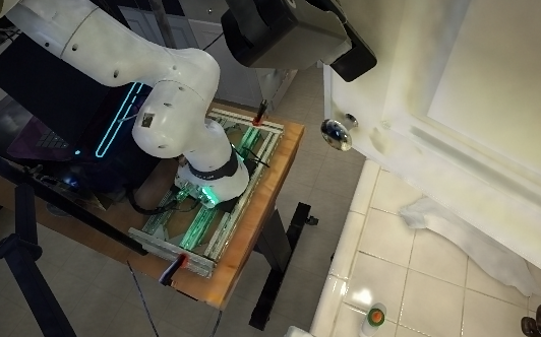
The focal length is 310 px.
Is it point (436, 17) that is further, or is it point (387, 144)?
point (387, 144)

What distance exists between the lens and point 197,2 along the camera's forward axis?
1535mm

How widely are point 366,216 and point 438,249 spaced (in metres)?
0.165

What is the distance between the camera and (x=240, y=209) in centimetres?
87.7

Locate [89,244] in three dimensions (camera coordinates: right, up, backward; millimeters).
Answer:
(-514, -216, -939)

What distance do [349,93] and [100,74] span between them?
1.580ft

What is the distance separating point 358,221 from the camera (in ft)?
2.351

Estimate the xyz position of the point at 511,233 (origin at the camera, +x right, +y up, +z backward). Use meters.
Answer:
(0.164, -0.045, -0.202)

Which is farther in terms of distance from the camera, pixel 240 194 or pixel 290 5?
pixel 240 194

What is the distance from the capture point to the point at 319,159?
1900 millimetres

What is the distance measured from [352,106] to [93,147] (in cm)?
76.2

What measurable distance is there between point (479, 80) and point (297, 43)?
0.101m

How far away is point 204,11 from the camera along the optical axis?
1564mm

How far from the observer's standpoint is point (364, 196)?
746 millimetres

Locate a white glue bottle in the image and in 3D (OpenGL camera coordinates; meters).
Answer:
[366,333], at (0.162, -0.276, -0.519)

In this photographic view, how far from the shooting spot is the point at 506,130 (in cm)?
15.3

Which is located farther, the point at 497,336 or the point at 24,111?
the point at 24,111

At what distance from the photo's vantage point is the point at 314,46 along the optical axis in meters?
0.124
